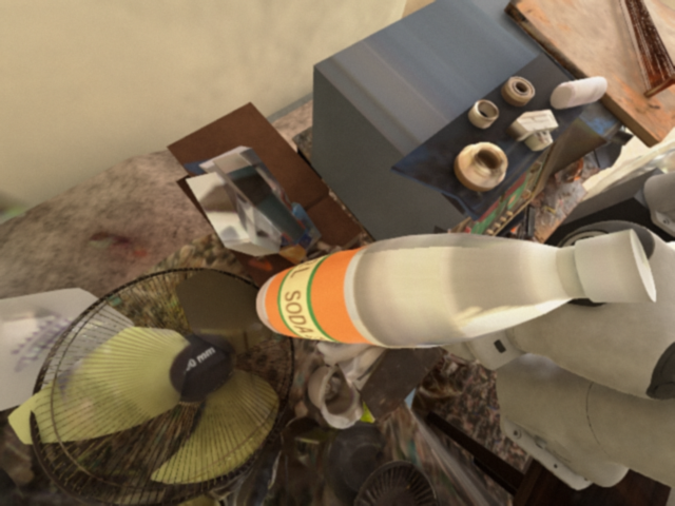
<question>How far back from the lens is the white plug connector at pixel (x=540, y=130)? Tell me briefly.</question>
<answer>Roughly 0.28 m.</answer>
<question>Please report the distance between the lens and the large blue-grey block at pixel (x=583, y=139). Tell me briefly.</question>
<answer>About 0.37 m.</answer>
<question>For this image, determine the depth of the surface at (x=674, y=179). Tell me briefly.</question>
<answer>I'd say 0.57 m.</answer>
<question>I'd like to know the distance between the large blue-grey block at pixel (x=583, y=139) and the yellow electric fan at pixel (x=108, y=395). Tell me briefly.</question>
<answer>About 0.85 m, straight-line.</answer>
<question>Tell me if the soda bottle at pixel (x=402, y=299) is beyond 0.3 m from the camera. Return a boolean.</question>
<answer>False</answer>
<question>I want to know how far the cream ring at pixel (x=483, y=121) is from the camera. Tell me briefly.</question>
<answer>That's 0.28 m.</answer>
